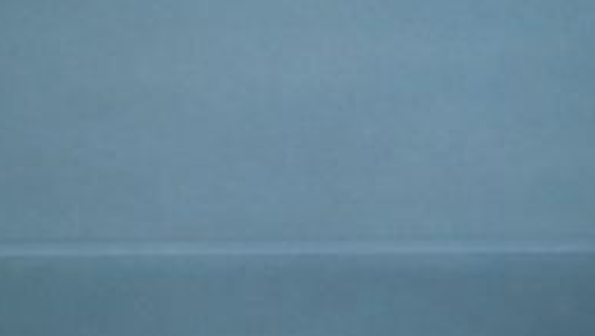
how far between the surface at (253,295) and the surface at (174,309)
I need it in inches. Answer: About 0.2in, straight-line.
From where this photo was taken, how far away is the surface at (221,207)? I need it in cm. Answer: I'd say 8.7cm.
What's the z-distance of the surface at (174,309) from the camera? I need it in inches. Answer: It's about 3.4in away.
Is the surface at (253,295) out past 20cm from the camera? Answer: No
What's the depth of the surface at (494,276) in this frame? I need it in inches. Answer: It's 3.3in away.
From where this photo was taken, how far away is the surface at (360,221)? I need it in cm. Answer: The depth is 8.5cm.
